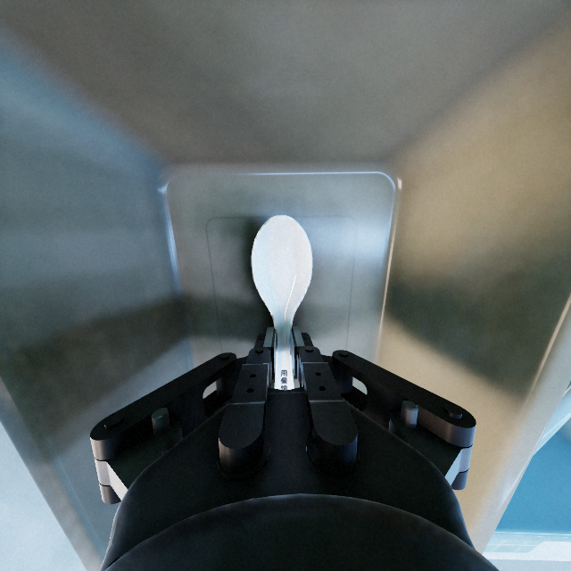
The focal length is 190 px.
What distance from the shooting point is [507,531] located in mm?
144

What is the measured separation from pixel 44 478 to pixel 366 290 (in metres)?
0.203

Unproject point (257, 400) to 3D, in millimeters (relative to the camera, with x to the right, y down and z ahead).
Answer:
(-10, 40, 67)

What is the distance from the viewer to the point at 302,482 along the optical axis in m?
0.048

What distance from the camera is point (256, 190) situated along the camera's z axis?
133 millimetres

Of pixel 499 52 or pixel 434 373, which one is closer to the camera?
pixel 499 52

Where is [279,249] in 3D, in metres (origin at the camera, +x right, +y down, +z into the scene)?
(-0.004, -0.025, 0.131)

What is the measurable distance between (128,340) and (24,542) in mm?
141

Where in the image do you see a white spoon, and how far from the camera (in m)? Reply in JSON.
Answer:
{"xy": [279, 270], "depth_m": 0.139}

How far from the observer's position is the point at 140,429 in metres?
0.066

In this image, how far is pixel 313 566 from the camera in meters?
0.018

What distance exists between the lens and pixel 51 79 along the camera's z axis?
0.229 feet

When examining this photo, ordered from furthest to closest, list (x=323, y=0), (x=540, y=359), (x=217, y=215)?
(x=217, y=215) → (x=540, y=359) → (x=323, y=0)

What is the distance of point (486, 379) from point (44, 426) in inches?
7.90

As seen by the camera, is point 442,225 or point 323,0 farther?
point 442,225

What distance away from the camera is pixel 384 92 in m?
0.079

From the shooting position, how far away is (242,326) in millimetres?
162

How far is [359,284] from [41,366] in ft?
0.586
